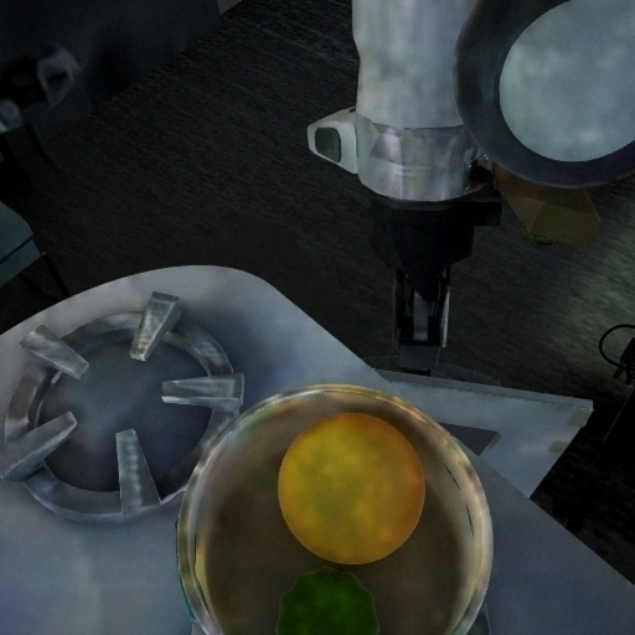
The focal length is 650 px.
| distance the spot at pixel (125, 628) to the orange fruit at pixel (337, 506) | 14 cm |
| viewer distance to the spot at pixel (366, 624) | 26 cm |
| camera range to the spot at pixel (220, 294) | 43 cm |
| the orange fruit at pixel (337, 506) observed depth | 26 cm |
